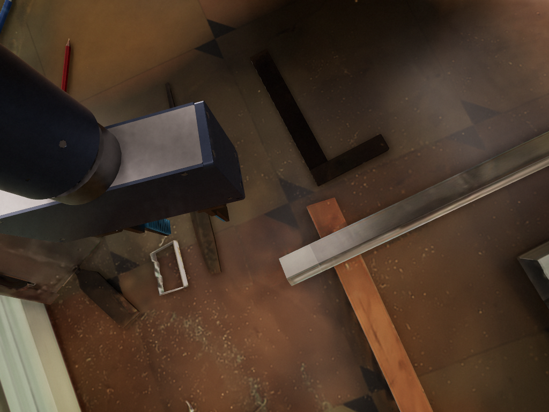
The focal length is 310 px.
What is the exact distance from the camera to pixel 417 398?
1.364ft

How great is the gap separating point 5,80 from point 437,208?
444 millimetres

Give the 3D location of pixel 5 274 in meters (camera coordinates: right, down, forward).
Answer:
(-0.346, 0.088, 0.398)

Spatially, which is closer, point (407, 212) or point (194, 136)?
point (194, 136)

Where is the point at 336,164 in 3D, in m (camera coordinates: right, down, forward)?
(0.096, -0.064, 0.478)

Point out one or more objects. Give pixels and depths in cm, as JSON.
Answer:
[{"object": "black try square", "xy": [298, 135], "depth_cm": 49.3}, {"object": "long silvery strip", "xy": [320, 251], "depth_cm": 43.4}, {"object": "red pencil", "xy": [62, 87], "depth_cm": 54.2}, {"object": "dark steel file", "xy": [197, 220], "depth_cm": 49.9}, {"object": "wooden batten", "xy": [401, 391], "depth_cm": 41.8}]

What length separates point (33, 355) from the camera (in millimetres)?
469

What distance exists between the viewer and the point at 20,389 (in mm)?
466

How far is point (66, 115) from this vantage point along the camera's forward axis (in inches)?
5.56

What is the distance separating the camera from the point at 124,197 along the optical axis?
19.3 cm

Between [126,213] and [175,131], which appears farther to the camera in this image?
[126,213]

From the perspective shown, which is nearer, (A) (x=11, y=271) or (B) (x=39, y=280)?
(A) (x=11, y=271)

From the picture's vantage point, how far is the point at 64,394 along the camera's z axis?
480 millimetres

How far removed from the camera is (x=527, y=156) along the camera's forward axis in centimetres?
42.2

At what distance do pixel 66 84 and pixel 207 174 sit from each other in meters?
0.525

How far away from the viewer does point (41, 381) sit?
464 millimetres

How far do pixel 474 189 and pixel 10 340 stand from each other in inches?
27.98

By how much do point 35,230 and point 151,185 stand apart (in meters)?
0.104
